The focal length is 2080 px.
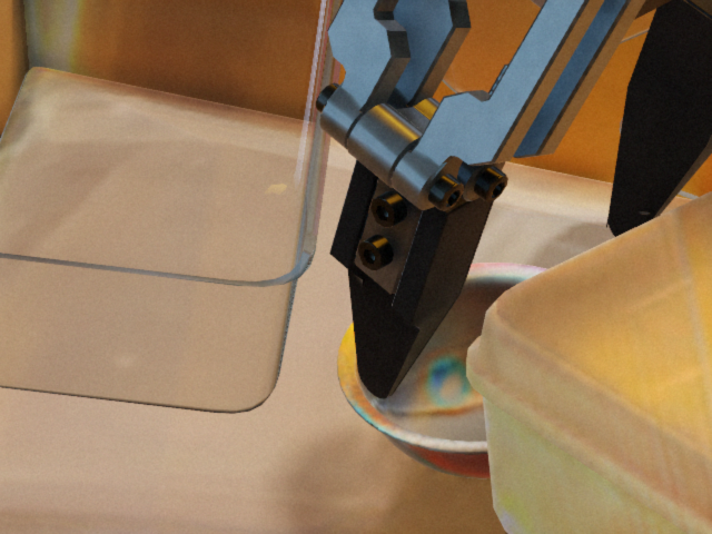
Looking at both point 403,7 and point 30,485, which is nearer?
point 403,7

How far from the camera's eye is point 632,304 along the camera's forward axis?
355 millimetres

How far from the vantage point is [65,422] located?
443 millimetres

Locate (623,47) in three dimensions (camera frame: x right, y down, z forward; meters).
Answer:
(0.073, -0.060, 0.565)

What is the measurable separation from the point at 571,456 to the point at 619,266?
38 millimetres

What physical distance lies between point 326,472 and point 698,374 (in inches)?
4.55

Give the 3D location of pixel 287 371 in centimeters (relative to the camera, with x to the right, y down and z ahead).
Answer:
(-1.5, 2.3, 46.0)

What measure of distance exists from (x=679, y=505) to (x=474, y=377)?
0.048 meters

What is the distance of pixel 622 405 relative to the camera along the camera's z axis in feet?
1.093

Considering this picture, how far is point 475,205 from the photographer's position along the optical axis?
0.338 meters

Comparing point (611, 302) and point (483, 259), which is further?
point (483, 259)

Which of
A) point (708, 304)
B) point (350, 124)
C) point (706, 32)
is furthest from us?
point (706, 32)

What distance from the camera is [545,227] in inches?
20.50

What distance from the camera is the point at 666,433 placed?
0.327 metres

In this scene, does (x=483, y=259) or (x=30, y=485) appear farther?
(x=483, y=259)

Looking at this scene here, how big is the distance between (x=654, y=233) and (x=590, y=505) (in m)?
0.055

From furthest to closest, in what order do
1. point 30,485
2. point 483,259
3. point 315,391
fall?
point 483,259
point 315,391
point 30,485

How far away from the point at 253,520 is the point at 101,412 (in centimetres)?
4.8

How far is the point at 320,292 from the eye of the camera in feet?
1.599

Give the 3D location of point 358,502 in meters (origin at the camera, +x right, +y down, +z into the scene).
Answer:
(0.001, 0.048, 0.424)

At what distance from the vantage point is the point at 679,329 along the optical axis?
0.348 metres

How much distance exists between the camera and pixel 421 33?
1.090 feet

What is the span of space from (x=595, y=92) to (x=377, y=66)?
0.260 metres
